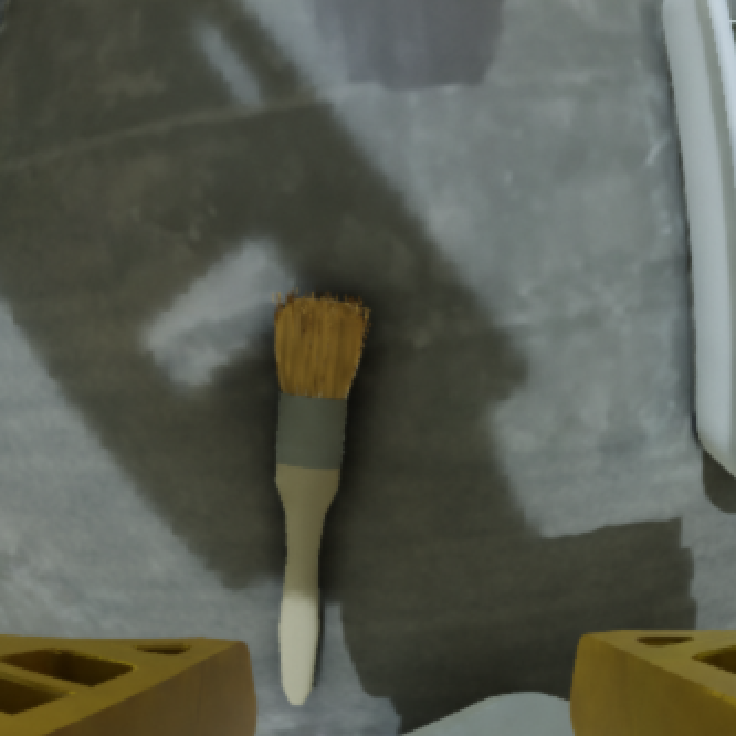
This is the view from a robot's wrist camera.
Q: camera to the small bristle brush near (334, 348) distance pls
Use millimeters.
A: Around 149 mm.
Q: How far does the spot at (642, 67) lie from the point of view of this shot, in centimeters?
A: Estimated at 14.3 cm.
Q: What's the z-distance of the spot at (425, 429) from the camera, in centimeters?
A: Its depth is about 16.5 cm.
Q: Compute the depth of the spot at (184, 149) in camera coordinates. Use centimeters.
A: The camera is 14.8 cm from the spot at (184, 149).
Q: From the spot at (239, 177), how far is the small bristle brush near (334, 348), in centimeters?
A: It's about 5.3 cm.
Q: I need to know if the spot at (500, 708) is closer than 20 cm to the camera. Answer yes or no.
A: yes
